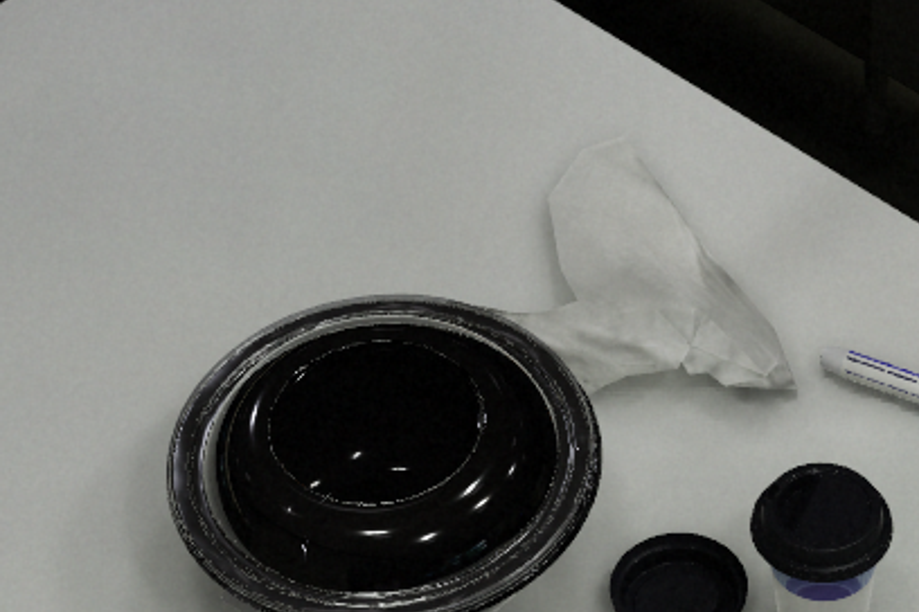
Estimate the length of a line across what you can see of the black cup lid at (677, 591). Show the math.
Actual span ≈ 8.1 cm
Opposite edges: (610, 591), (747, 591)
Span in the image = 747 − 610 = 137 px
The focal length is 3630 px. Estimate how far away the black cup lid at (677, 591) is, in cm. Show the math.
Depth = focal length × actual span / span in the image = 3630 × 8.1 / 137 = 214.6 cm
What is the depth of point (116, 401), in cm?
231.2
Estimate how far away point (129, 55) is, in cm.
253.0
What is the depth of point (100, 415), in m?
2.305
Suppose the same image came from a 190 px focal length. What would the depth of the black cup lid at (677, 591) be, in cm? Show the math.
Depth = focal length × actual span / span in the image = 190 × 8.1 / 137 = 11.2 cm
